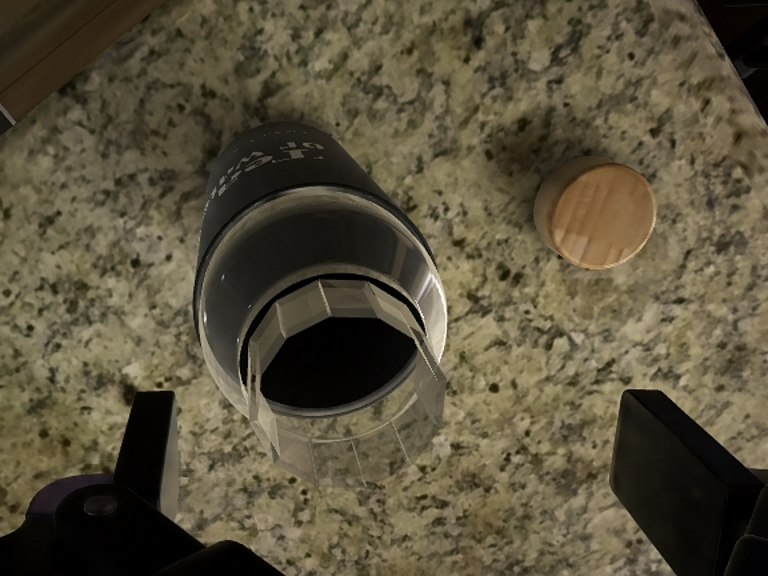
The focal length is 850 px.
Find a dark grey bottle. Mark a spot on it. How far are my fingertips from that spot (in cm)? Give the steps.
Where the fingertips would meet: at (384, 409), depth ≈ 17.3 cm
Dark grey bottle: at (320, 375), depth ≈ 28.2 cm
Forward = object depth - fingertip depth = 28.2 - 17.3 = 10.9 cm
Right of the fingertips ≈ -0.6 cm
Down from the fingertips ≈ 0.4 cm
Total distance = √(forward² + right² + down²) = √(10.9² + (-0.6)² + 0.4²) = 10.9 cm
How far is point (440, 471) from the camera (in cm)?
44.8
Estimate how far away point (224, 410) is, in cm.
43.2
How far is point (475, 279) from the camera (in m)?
0.417
